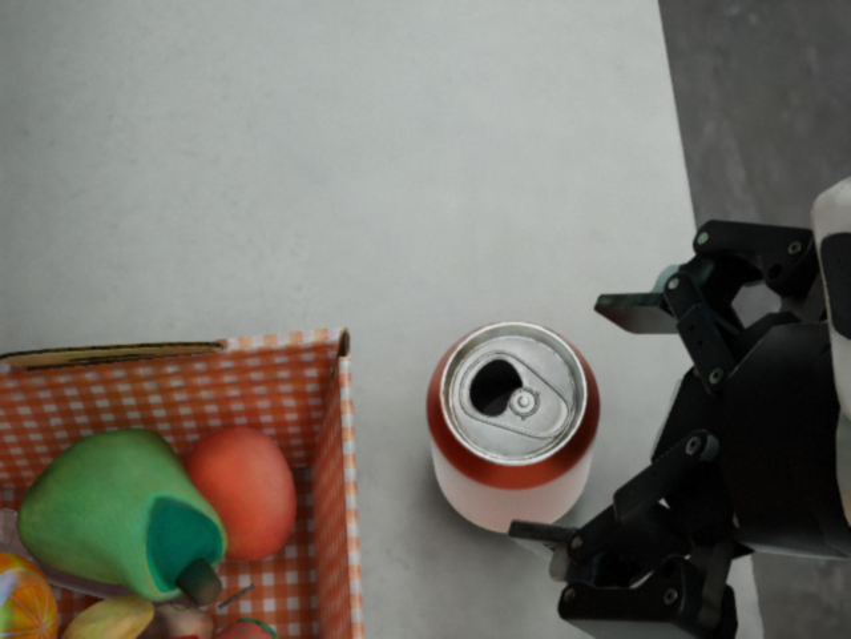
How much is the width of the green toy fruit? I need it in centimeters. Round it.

Roughly 8 centimeters.

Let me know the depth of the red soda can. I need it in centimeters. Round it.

Roughly 71 centimeters.

